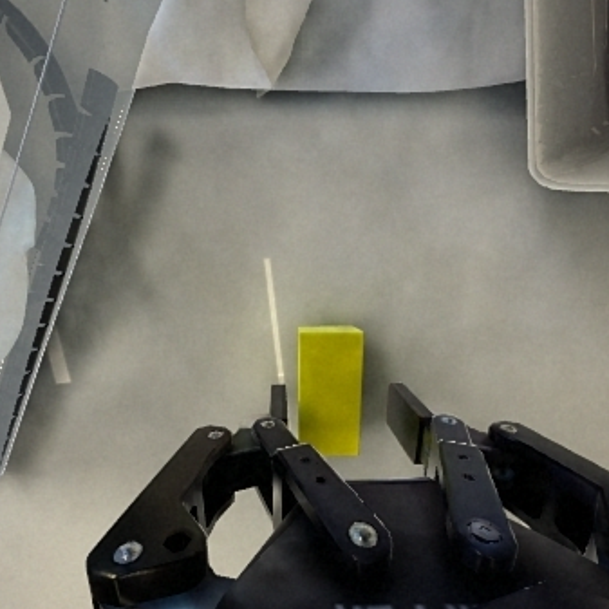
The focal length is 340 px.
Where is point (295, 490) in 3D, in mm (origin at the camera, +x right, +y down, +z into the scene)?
(-3, 48, 79)

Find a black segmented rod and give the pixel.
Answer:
[71, 239]

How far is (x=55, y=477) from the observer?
0.549ft

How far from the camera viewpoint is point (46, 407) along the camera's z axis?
16.6 cm

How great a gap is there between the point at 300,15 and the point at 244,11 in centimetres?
3.1

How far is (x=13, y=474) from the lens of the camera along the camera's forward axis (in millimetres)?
165

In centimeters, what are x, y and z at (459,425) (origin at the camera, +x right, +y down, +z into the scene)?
(5.4, 4.5, 11.7)

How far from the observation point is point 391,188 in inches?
7.06

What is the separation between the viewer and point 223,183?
0.171 metres

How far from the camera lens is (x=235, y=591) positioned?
56 millimetres

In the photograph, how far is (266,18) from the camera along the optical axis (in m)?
0.157

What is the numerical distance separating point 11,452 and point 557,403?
0.307m

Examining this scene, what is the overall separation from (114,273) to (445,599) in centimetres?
17.8

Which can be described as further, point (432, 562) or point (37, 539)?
point (37, 539)

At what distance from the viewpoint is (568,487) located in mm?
94

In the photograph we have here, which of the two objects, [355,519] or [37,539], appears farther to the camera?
[37,539]

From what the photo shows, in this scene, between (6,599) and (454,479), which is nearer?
(454,479)

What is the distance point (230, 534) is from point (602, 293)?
248 millimetres
